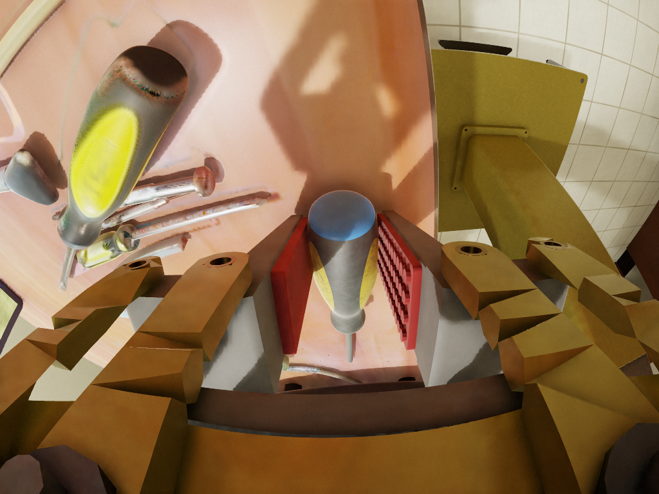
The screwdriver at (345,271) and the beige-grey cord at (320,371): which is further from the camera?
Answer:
the beige-grey cord
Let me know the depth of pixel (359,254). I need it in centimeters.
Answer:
9.1 centimeters
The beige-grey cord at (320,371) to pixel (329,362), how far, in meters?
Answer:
0.016 meters
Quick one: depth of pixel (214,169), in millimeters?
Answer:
95 millimeters
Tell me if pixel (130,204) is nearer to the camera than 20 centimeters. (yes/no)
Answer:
yes
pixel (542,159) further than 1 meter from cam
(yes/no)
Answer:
no
